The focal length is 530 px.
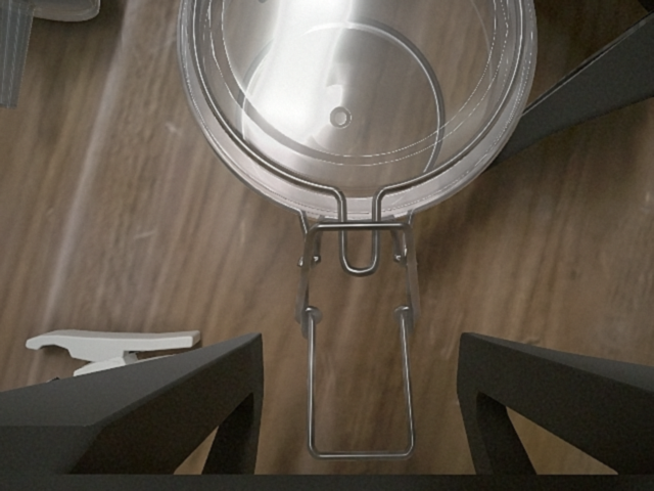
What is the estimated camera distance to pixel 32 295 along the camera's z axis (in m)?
0.195

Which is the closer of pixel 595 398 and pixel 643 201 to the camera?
pixel 595 398

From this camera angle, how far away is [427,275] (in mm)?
194

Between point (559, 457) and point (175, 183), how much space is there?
0.574ft

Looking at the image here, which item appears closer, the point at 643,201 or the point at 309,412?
the point at 309,412

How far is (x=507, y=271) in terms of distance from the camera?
194 mm

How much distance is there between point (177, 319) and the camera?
195 mm

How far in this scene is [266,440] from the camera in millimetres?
196

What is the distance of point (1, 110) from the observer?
7.63 inches

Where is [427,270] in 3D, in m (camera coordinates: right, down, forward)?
(0.037, 0.009, 0.194)

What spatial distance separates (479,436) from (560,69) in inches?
5.86

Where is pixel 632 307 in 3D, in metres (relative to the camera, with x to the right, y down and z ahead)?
(0.113, 0.023, 0.194)

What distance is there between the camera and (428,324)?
0.195 m

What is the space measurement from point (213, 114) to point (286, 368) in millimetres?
113

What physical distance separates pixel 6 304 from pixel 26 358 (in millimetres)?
21

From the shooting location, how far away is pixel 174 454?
2.20 inches
